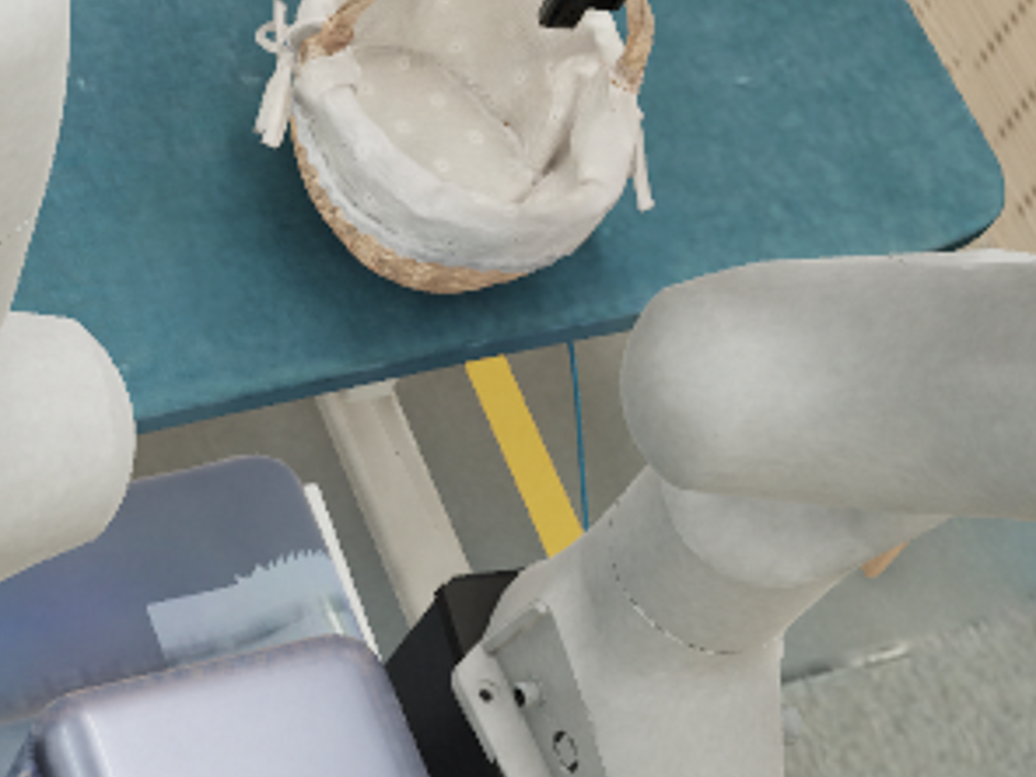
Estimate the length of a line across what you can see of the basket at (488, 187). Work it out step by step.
Real span: about 22.8 cm
Opposite edges: (263, 101), (636, 101)
Span in the image = 636 - 263 = 373 px
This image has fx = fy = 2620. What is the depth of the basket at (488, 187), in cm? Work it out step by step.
Depth = focal length * real span / span in the image = 2620 * 22.8 / 373 = 160.2 cm
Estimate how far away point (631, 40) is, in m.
1.53
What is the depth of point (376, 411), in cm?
241.3
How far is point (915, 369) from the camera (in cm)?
109.6
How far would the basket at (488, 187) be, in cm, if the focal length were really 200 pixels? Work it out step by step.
Depth = focal length * real span / span in the image = 200 * 22.8 / 373 = 12.2 cm
